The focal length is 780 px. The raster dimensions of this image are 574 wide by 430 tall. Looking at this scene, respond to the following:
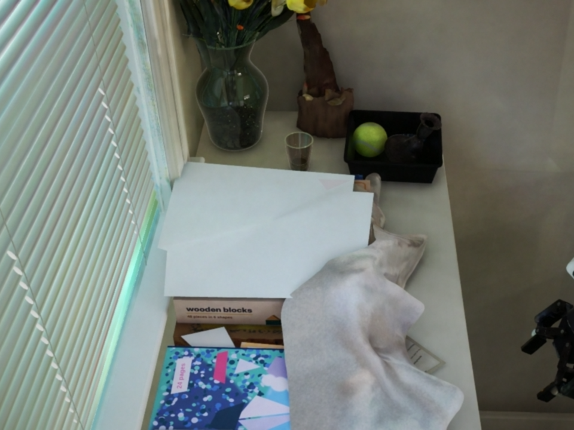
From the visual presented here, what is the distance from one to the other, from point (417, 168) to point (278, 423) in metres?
0.587

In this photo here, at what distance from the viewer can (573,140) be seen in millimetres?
1586

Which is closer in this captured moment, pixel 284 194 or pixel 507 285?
pixel 284 194

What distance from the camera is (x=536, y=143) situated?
1.598 meters

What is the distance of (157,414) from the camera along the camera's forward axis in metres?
0.951

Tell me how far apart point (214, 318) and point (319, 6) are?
26.09 inches

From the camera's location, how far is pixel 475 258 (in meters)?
1.816

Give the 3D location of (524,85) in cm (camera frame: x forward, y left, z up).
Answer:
(151.2, -46.1, 25.3)

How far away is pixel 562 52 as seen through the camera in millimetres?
1462

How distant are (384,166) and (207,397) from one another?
571 millimetres

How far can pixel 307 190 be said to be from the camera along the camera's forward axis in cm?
120.2

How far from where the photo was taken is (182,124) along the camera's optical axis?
4.017 feet

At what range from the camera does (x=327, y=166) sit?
4.712 ft

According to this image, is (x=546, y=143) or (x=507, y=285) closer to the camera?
(x=546, y=143)

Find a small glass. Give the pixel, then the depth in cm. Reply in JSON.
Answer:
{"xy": [302, 160], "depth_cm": 140.0}

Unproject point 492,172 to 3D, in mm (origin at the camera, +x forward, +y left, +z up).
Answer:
(1651, -438, 91)

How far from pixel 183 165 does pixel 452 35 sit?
0.578 meters

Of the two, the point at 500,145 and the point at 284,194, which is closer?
the point at 284,194

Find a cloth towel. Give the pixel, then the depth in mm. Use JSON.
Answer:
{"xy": [332, 372], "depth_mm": 967}

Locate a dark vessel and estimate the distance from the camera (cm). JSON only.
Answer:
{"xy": [414, 153], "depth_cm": 139.3}

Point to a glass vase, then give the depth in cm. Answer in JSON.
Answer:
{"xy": [238, 93], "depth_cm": 138.7}

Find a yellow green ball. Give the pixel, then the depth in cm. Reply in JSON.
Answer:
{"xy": [365, 144], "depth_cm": 140.9}
